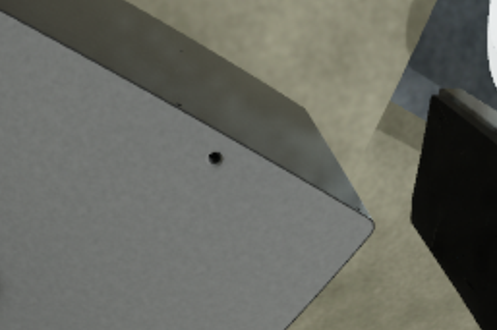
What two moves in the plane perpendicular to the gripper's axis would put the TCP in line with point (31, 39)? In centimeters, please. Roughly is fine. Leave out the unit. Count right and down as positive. (-11, 3)
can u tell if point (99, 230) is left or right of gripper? left
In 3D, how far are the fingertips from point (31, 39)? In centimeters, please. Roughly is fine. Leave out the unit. 28
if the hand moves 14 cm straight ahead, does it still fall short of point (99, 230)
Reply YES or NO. YES
